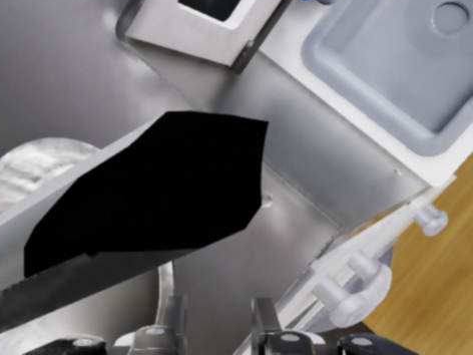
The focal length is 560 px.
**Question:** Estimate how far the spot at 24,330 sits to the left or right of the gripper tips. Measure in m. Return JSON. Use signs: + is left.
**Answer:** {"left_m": 0.102}

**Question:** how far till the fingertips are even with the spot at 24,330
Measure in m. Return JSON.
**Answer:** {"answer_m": 0.095}

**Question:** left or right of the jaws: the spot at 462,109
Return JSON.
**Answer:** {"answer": "right"}

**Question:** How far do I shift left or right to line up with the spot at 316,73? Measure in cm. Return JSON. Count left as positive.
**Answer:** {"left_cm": -10.5}

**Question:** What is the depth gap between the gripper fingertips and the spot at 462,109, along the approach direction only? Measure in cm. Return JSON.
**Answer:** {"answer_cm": 35.1}

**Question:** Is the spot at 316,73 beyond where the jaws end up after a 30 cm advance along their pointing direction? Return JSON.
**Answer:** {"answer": true}

